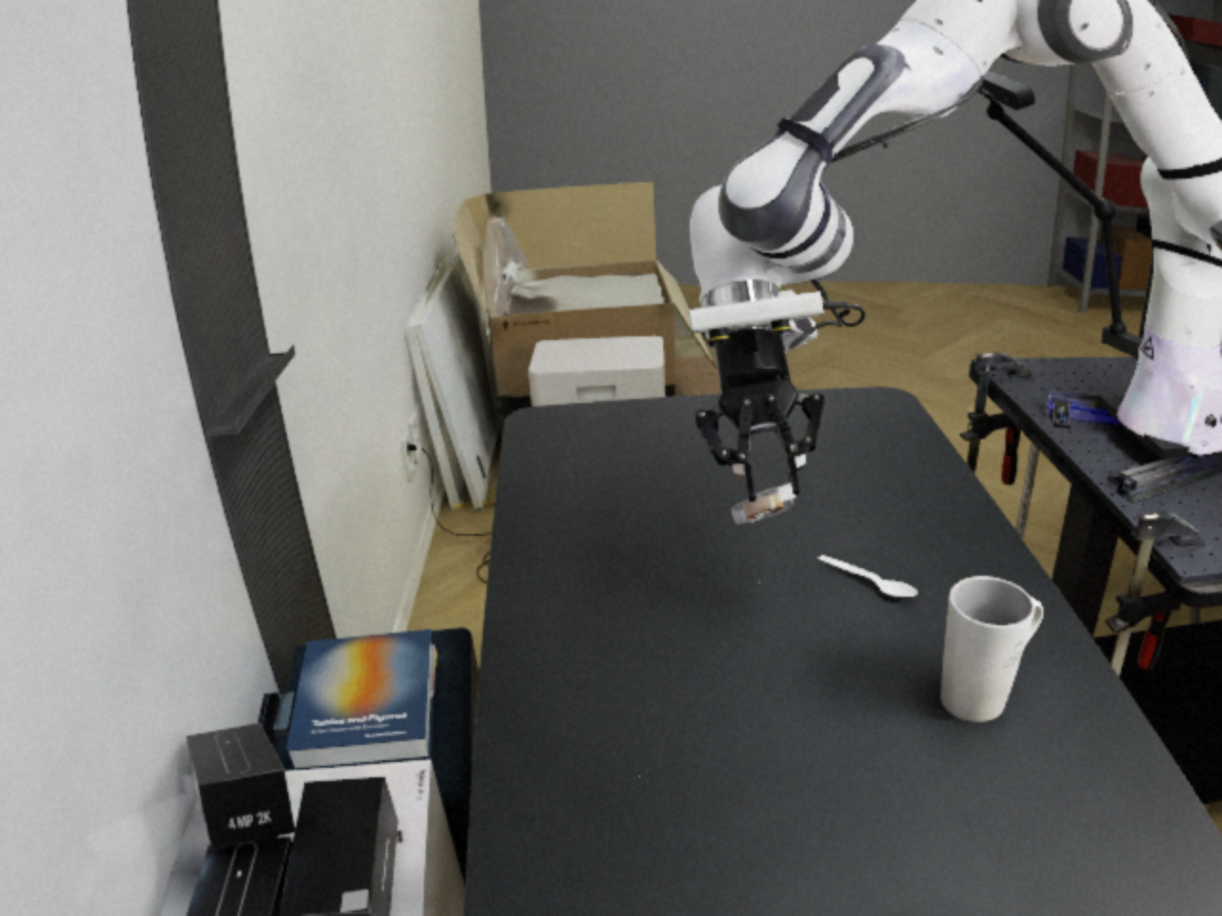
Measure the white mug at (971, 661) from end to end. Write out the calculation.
Actual size: about 14.4 cm
Endpoints: (950, 712), (1006, 581)
Size in the image = sqrt((1006 - 950)^2 + (712 - 581)^2) = 142 px
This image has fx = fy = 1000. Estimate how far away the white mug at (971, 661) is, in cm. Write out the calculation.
Distance from the camera = focal length * actual size / size in the image = 1000 * 14.4 / 142 = 101.4 cm
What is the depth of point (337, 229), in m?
1.89
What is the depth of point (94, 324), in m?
0.93
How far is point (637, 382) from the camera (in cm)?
245.6
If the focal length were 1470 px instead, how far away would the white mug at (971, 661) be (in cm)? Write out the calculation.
Distance from the camera = focal length * actual size / size in the image = 1470 * 14.4 / 142 = 149.1 cm
